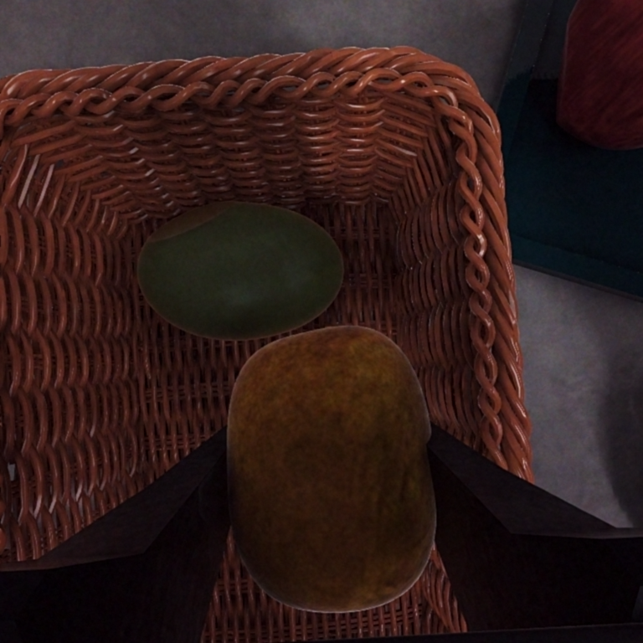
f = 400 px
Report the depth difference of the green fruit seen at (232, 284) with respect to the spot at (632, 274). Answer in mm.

About -54 mm.

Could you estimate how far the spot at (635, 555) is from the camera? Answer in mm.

About 46 mm.

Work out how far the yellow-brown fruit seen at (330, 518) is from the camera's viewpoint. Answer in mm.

About 86 mm.

